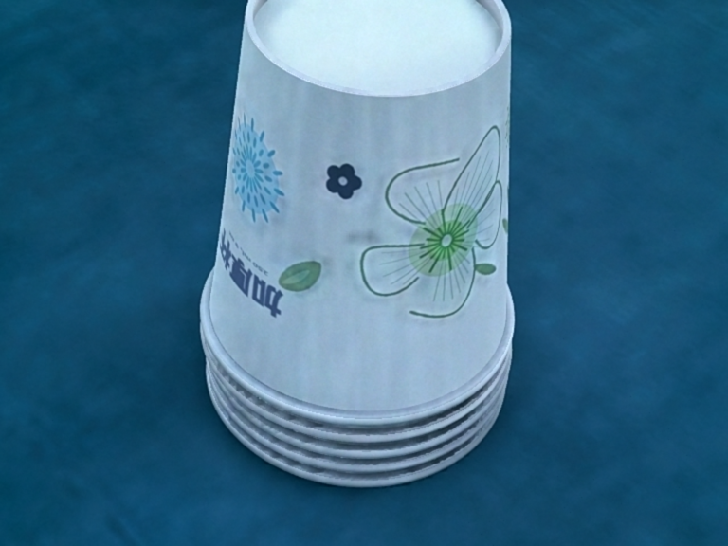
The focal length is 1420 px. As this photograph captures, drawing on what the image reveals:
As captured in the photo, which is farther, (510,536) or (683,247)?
(683,247)

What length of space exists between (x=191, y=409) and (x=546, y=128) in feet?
0.494

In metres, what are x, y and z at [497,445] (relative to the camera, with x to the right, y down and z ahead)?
(0.031, 0.041, 0.334)

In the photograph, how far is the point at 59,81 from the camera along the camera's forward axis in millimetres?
431

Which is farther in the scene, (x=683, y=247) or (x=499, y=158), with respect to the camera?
(x=683, y=247)

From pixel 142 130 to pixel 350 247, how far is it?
15.3 centimetres

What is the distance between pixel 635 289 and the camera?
376 mm

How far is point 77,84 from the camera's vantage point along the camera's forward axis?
0.430 metres

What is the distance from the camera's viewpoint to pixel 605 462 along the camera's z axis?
13.08 inches

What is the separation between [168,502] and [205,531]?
0.038 ft

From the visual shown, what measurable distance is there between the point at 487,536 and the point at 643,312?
3.38 inches

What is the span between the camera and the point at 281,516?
12.45 inches

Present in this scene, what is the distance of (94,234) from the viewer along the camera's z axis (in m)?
0.381

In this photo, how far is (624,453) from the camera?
334 mm

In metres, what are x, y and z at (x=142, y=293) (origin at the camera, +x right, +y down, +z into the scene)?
(-0.057, 0.005, 0.366)

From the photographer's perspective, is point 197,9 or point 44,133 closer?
point 44,133

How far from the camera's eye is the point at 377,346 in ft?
0.971
